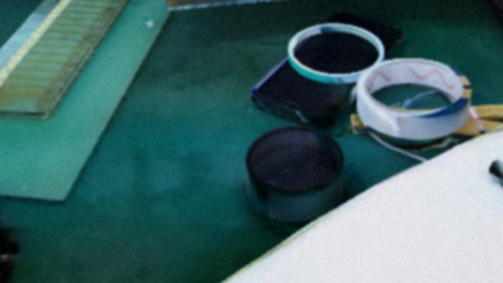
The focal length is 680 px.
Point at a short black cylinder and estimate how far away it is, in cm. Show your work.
Position in the image: (308, 183)
Edges: (246, 173), (343, 173)
Apparent span = 343 − 246 = 97 px
True span ≈ 6.3 cm
Distance = focal length × true span ÷ apparent span = 680 × 6.3 ÷ 97 = 44.2 cm
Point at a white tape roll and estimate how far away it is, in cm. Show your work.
Position in the image: (454, 79)
Edges: (356, 99), (470, 99)
Apparent span = 470 − 356 = 114 px
True span ≈ 8.5 cm
Distance = focal length × true span ÷ apparent span = 680 × 8.5 ÷ 114 = 50.7 cm
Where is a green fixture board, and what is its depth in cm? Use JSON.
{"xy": [63, 63], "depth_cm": 57.9}
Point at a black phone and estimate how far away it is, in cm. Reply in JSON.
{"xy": [268, 89], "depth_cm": 54.7}
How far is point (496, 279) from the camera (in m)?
0.323
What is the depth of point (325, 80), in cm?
55.5
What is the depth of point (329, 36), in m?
0.616
